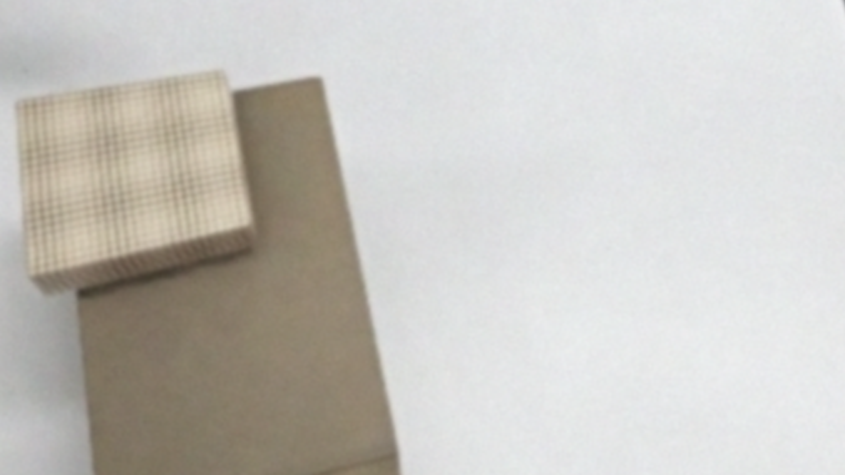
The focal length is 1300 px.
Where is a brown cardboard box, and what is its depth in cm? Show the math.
Pixel: (279, 376)
Edges: (82, 352), (367, 293)
Apparent size = sqrt((367 - 82)**2 + (352 - 293)**2) = 291 px
Physical size ~ 14.1 cm
Depth = focal length * physical size / apparent size = 1300 * 14.1 / 291 = 63.0 cm
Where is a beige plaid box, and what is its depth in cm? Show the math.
Pixel: (108, 180)
Edges: (22, 199), (243, 163)
Apparent size = sqrt((243 - 22)**2 + (199 - 163)**2) = 224 px
Physical size ~ 10.8 cm
Depth = focal length * physical size / apparent size = 1300 * 10.8 / 224 = 62.7 cm
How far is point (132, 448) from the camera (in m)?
0.622
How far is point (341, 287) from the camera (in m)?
0.668
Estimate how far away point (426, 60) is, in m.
0.879
